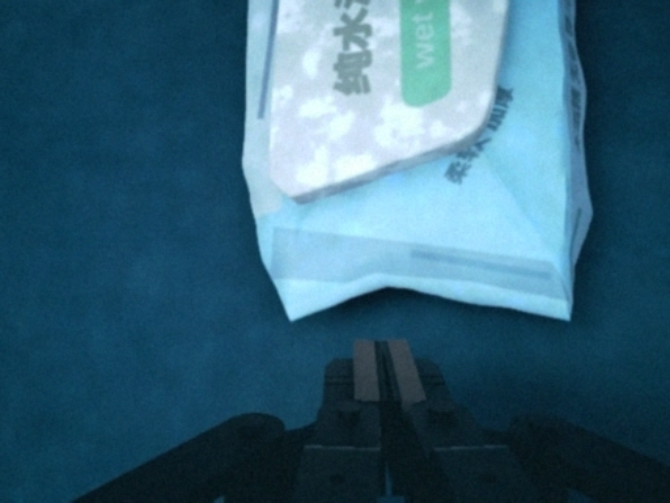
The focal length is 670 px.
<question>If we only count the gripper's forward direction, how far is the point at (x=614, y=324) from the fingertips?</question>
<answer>52mm</answer>
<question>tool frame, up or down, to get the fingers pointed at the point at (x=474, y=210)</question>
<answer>Up</answer>
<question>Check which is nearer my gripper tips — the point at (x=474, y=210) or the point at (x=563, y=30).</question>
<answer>The point at (x=474, y=210)</answer>
